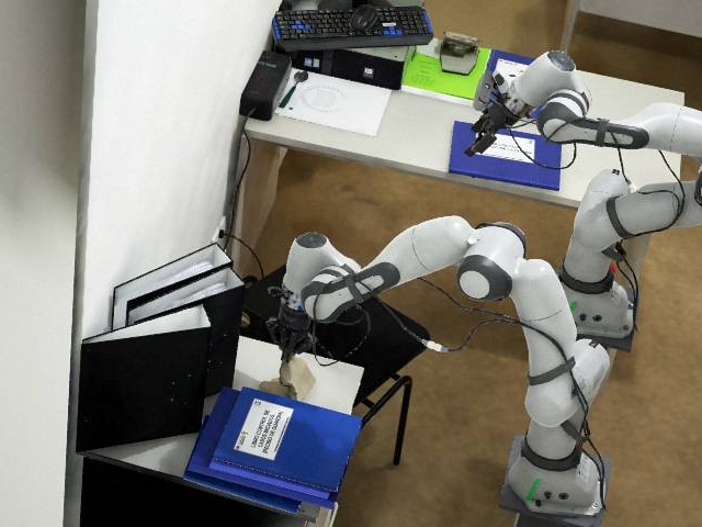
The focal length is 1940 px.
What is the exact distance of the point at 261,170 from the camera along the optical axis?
5.80m

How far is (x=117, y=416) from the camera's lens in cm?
438.0

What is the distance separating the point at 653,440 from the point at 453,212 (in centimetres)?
107.9

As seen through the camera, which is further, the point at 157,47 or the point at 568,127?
the point at 568,127

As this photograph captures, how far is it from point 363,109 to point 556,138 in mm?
1039

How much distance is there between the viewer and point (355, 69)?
18.000 ft

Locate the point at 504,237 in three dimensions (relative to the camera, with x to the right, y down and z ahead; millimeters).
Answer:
(329, -55, 4169)

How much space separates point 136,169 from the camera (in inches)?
168.12

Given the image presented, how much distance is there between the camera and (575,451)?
4.38 meters

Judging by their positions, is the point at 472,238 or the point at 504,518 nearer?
the point at 472,238

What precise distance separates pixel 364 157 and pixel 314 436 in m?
1.12

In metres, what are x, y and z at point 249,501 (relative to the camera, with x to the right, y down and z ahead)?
(-0.230, 0.539, 4.394)

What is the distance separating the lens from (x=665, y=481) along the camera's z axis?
554.8cm

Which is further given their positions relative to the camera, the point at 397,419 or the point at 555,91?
the point at 397,419

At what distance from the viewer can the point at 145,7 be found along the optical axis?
12.957 feet

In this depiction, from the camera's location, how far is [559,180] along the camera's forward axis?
17.347ft

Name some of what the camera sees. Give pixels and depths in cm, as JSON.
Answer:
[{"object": "black binder", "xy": [167, 367], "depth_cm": 432.2}, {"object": "blue ledger book", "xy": [267, 447], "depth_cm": 436.3}, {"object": "black keyboard", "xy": [299, 25], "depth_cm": 545.4}]

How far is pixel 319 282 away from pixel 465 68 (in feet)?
4.84
